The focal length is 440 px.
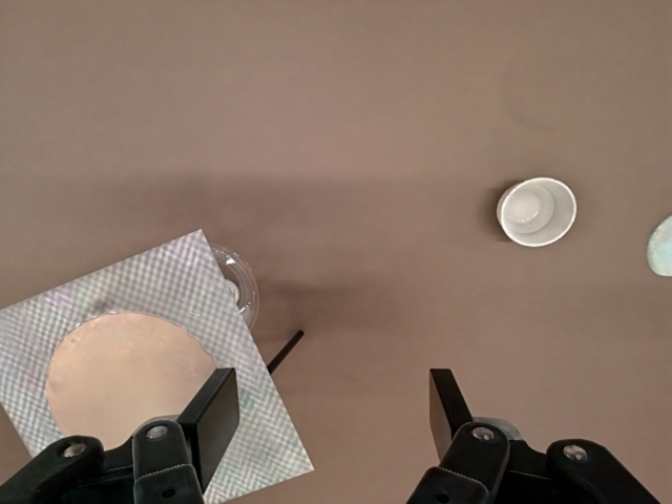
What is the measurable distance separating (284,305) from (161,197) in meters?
0.11

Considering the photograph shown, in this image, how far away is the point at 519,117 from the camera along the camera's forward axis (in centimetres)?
28.3

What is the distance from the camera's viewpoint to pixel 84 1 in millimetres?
279

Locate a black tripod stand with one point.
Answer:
(274,363)

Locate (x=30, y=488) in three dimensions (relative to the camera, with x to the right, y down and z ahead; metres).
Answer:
(-0.064, 0.050, 0.092)

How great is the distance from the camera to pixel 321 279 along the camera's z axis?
0.31m

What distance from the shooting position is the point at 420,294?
12.27 inches

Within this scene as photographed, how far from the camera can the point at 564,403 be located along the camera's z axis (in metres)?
0.33

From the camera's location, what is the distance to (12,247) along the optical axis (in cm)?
31.7

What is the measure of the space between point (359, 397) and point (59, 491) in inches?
10.02

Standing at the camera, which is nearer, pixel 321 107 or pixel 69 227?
pixel 321 107

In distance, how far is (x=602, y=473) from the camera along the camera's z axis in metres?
0.09

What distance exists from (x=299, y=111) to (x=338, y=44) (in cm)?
4.8

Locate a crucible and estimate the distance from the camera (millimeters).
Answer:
(522, 217), 295 millimeters

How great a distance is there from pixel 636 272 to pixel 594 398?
9.8 centimetres

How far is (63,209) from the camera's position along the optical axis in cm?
30.9

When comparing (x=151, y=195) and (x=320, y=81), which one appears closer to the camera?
(x=320, y=81)

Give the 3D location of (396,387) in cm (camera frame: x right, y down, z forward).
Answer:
(4.5, 10.2, 32.8)

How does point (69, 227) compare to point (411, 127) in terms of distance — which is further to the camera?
point (69, 227)
